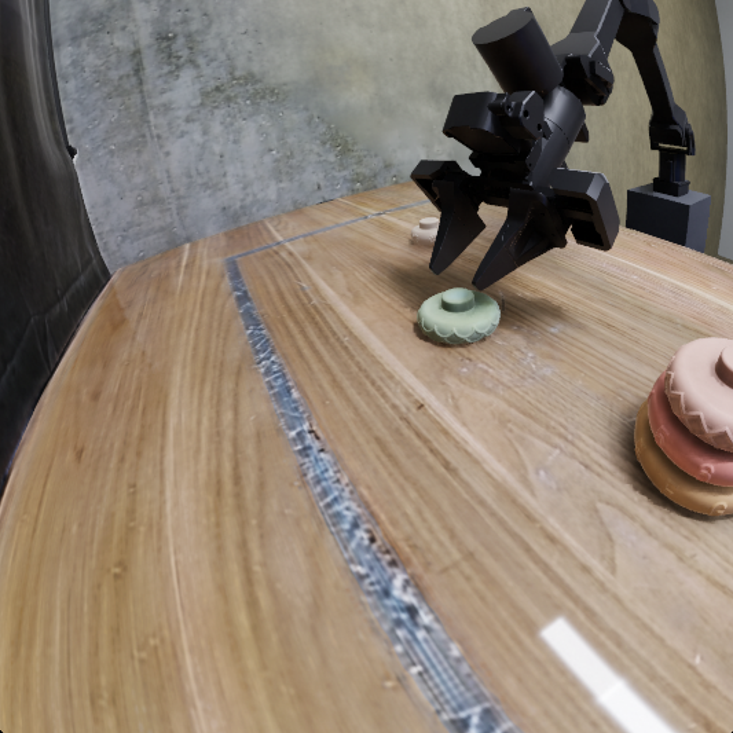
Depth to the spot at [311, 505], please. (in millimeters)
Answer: Somewhere near 192 millimetres.
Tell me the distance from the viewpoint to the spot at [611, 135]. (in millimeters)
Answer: The spot at [611, 135] sits about 1035 millimetres away.
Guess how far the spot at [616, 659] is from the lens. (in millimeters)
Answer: I'd say 98 millimetres.
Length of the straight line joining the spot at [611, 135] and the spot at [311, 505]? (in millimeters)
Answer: I'd say 1536 millimetres.
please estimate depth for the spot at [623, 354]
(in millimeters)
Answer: Maybe 234 millimetres.
